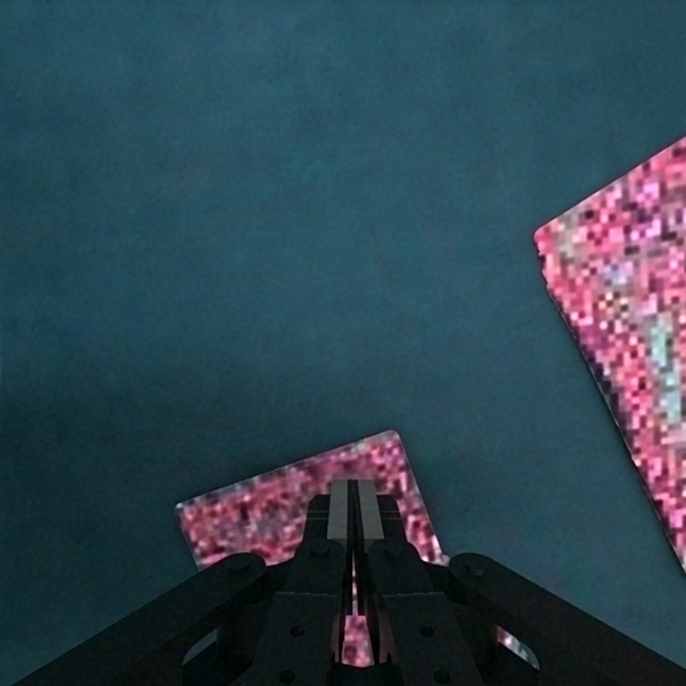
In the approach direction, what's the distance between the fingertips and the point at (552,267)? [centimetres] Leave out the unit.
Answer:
1.7
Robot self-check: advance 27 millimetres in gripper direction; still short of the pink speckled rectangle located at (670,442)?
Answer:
no
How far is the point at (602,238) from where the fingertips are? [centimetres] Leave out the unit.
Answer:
12.2
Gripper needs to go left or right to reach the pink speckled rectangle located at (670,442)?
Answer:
right
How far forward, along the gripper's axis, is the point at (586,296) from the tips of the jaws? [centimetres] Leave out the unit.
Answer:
1.6
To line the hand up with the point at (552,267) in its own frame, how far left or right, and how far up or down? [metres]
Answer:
right: 0.066, up: 0.080
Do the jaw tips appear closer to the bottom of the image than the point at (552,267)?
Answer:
yes
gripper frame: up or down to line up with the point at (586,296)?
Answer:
up
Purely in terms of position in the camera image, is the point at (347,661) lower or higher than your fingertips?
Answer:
lower
